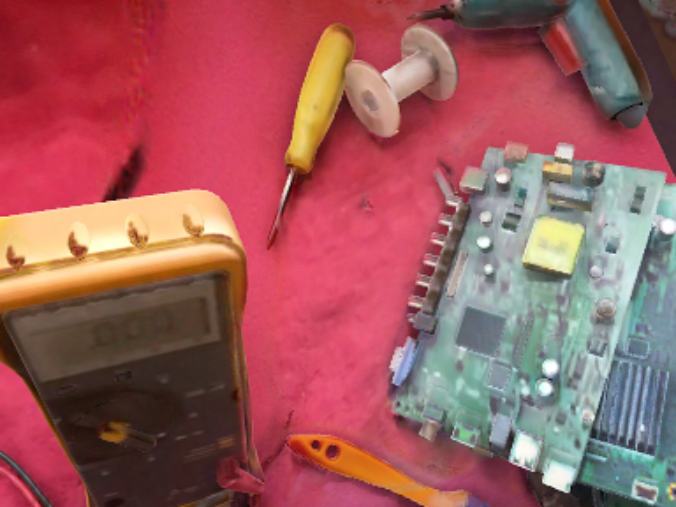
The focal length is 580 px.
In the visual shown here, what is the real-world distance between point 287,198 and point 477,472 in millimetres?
215

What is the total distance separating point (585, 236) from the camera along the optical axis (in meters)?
0.354

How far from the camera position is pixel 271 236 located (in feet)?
1.190

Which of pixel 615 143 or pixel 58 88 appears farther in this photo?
pixel 615 143

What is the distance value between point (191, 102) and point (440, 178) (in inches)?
6.79

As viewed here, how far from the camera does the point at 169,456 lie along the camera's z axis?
0.867 feet

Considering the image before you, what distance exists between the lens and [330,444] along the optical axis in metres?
0.343

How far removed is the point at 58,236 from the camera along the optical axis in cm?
18.7

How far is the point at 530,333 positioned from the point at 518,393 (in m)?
0.037

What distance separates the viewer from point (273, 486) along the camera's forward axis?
0.336 m

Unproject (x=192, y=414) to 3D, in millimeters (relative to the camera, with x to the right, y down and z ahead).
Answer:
(-62, 69, 249)

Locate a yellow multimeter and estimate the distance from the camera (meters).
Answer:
[148,326], 0.206 meters

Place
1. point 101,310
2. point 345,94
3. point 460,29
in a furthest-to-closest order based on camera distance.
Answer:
1. point 460,29
2. point 345,94
3. point 101,310

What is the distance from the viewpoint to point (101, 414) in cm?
22.8

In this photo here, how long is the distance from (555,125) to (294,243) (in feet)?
0.767

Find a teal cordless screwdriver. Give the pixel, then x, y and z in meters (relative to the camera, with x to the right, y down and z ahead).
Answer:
(553, 2), at (0.161, -0.187, 0.426)

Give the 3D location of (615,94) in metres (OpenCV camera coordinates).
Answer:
(0.210, -0.121, 0.430)

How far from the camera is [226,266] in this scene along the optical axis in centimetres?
19.9

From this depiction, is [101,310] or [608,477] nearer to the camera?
[101,310]
